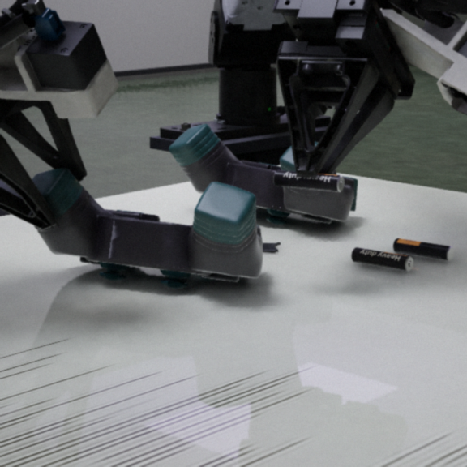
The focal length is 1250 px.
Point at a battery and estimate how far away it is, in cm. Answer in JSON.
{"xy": [400, 245], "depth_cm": 86.3}
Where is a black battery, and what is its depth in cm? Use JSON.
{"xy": [321, 182], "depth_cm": 74.7}
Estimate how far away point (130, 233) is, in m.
0.769
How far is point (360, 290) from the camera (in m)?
0.774
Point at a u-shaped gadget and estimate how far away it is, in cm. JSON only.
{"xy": [127, 235], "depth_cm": 76.9}
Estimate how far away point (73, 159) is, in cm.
78.1
